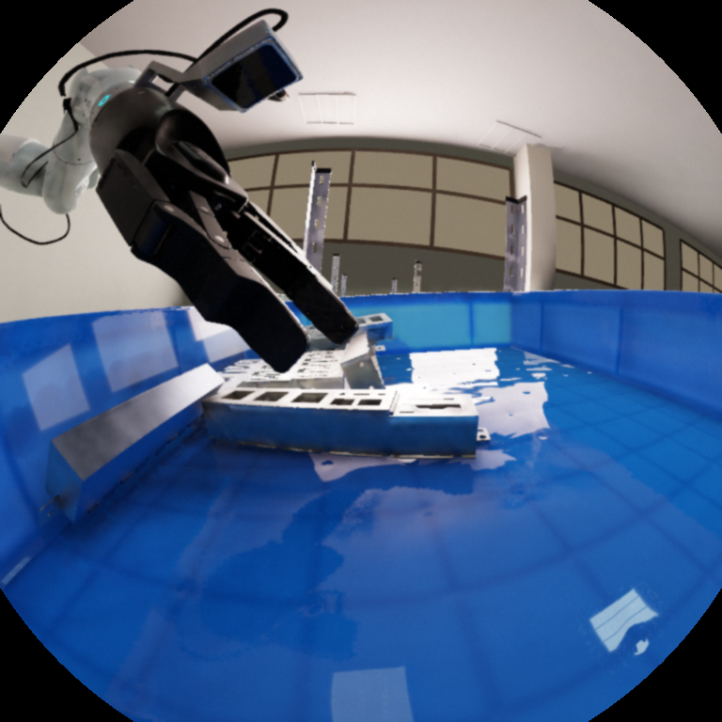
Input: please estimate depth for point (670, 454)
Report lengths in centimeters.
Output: approximately 7.0 cm
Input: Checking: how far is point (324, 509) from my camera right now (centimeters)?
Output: approximately 8.3 cm
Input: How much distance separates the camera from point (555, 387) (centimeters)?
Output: approximately 17.7 cm
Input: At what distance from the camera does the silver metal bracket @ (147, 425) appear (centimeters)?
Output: approximately 8.6 cm
